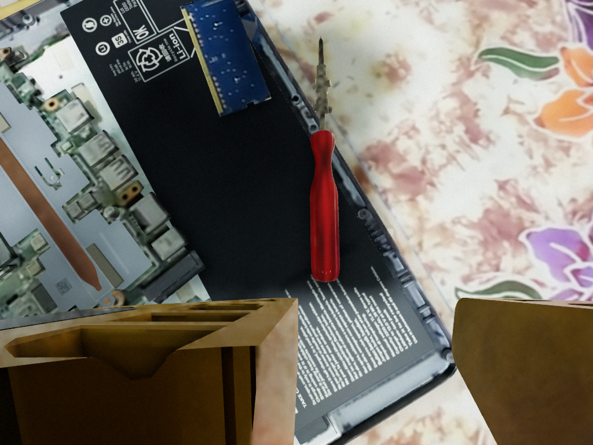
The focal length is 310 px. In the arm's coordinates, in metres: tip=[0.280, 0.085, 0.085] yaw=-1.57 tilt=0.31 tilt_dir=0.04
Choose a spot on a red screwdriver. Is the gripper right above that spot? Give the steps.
Red screwdriver: at (324, 210)
Going straight down, the gripper lands at: (333, 288)
Error right in the picture ≈ -0.005 m
Error up in the picture ≈ 0.038 m
Picture right, in the arm's axes = (cos(yaw), sin(yaw)) = (cos(-1.57), sin(-1.57)) = (0.001, -1.000)
Picture up, in the arm's axes = (-sin(yaw), cos(yaw)) = (1.000, 0.001)
Move = error right · picture right + error up · picture up = -0.005 · (0.001, -1.000) + 0.038 · (1.000, 0.001) = (0.038, 0.005) m
Goal = tip + move = (0.280, 0.085) + (0.038, 0.005) = (0.318, 0.090) m
Distance to move = √(0.038² + 0.005²) = 0.038 m
Lined up (within 0.02 m)? 0.038 ≥ 0.02, so no
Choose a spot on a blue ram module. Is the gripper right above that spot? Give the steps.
Blue ram module: at (235, 66)
Going straight down, the gripper lands at: (333, 288)
Error right in the picture ≈ -0.052 m
Error up in the picture ≈ 0.119 m
Picture right, in the arm's axes = (cos(yaw), sin(yaw)) = (cos(-1.57), sin(-1.57)) = (0.001, -1.000)
Picture up, in the arm's axes = (-sin(yaw), cos(yaw)) = (1.000, 0.001)
Move = error right · picture right + error up · picture up = -0.052 · (0.001, -1.000) + 0.119 · (1.000, 0.001) = (0.119, 0.052) m
Goal = tip + move = (0.280, 0.085) + (0.119, 0.052) = (0.399, 0.137) m
Distance to move = √(0.119² + 0.052²) = 0.130 m
Lined up (within 0.02 m)? 0.130 ≥ 0.02, so no
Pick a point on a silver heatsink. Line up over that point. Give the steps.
Silver heatsink: at (72, 278)
Going straight down, the gripper lands at: (333, 288)
Error right in the picture ≈ -0.128 m
Error up in the picture ≈ 0.005 m
Picture right, in the arm's axes = (cos(yaw), sin(yaw)) = (cos(-1.57), sin(-1.57)) = (0.001, -1.000)
Picture up, in the arm's axes = (-sin(yaw), cos(yaw)) = (1.000, 0.001)
Move = error right · picture right + error up · picture up = -0.128 · (0.001, -1.000) + 0.005 · (1.000, 0.001) = (0.005, 0.128) m
Goal = tip + move = (0.280, 0.085) + (0.005, 0.128) = (0.285, 0.213) m
Distance to move = √(0.005² + 0.128²) = 0.128 m
Lined up to begin with (within 0.02 m)? 0.128 ≥ 0.02, so no
